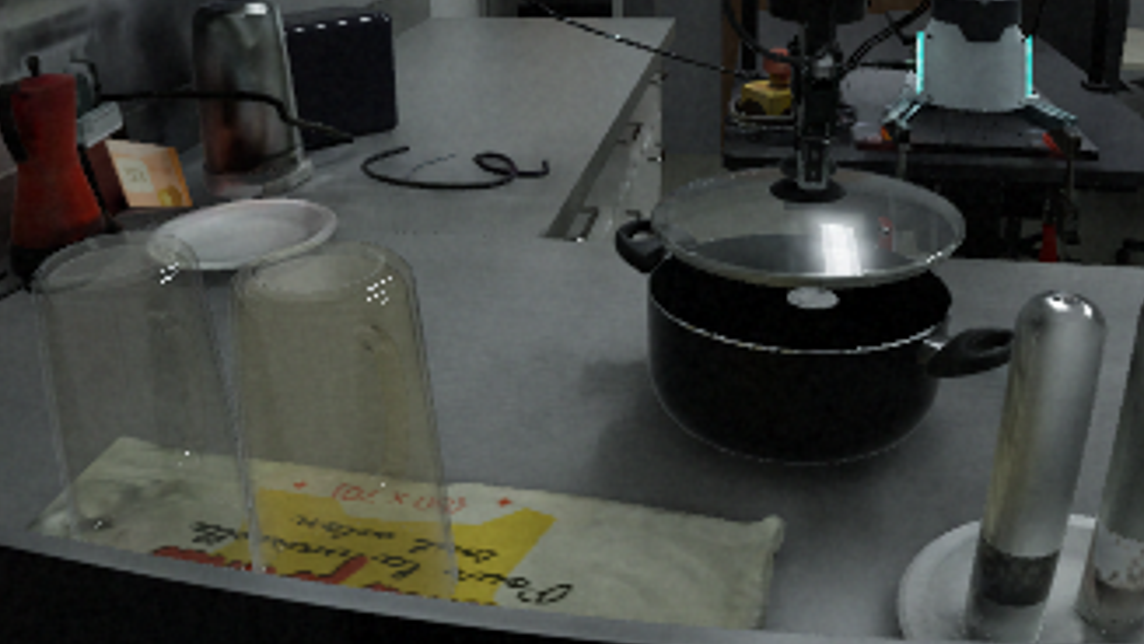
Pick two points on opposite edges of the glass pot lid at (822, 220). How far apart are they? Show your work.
Actual span ≈ 24.0 cm
Opposite edges: (654, 209), (964, 231)
Apparent span = sqrt((964 - 654)^2 + (231 - 209)^2) = 311 px
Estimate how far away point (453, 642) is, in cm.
51.4
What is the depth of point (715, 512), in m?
0.761
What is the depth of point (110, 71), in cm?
153.2
